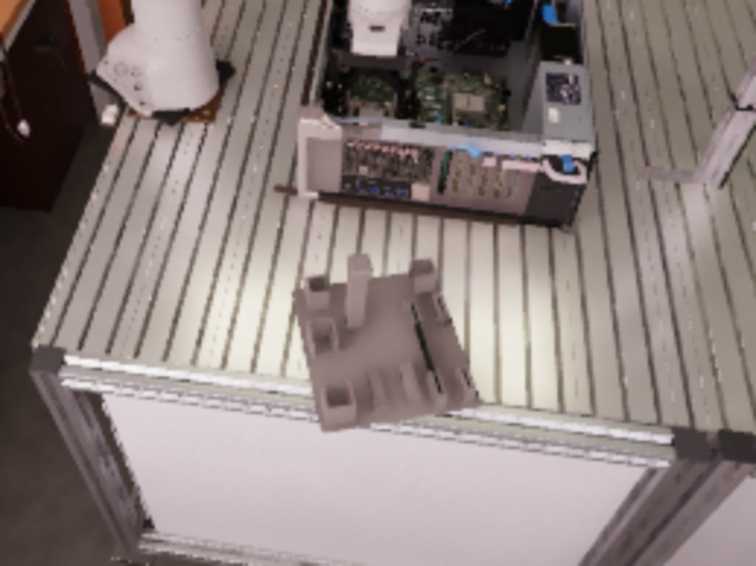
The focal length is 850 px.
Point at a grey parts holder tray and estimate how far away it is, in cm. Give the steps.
Location: (389, 363)
Edges: (366, 254), (401, 419)
Apparent span = sqrt((401 - 366)^2 + (419 - 254)^2) = 169 px
Actual span ≈ 21.8 cm
Depth = focal length * actual span / apparent span = 850 * 21.8 / 169 = 109.6 cm
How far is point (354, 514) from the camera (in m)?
1.423
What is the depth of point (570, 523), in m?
1.312
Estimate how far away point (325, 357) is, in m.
1.130
